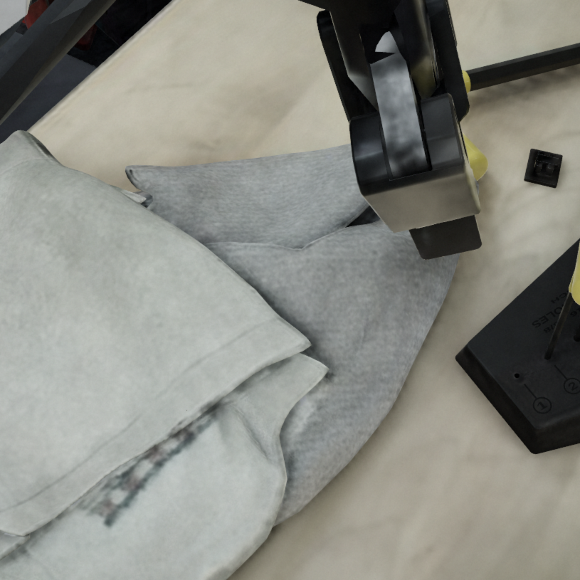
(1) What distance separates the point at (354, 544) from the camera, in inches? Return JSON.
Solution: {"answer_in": 15.8}
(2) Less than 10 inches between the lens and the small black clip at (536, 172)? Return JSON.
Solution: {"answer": false}
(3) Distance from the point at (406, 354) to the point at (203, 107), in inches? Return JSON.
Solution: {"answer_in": 7.8}
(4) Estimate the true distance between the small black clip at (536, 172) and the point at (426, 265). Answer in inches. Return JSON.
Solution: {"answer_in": 4.7}
